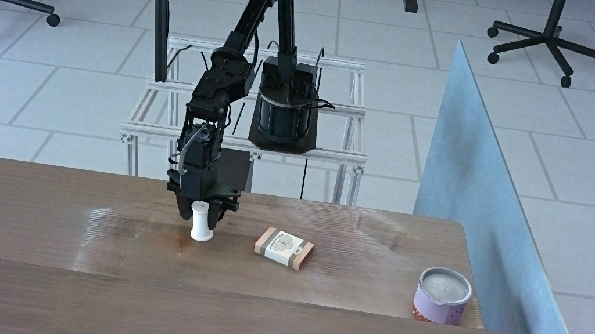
**which one closer to camera, the surface at 163,138 or the surface at 324,258?**
surface at 324,258

**Which of the two, the surface at 173,240 or the surface at 200,320, is further from the camera?**
surface at 173,240

**Is the surface at 305,128 more distant from the camera than 300 centimetres? Answer yes or no.**
No.

**How far away from the viewer does the surface at 54,330 sit? Give it in cm.**
65.2

**Looking at this photo, what's the depth of the surface at 108,282? Give it in cm.**
71.2

**what's the real distance the surface at 163,138 to the surface at 305,128
Give it in cm.**
25.9

**If you measured straight from the surface at 173,240 to the surface at 108,282 with a ruler, what would you get? Give it in cm.**
27.8

**What's the spatial distance between the surface at 324,258 and the surface at 54,330? Give it in cm.**
43.4

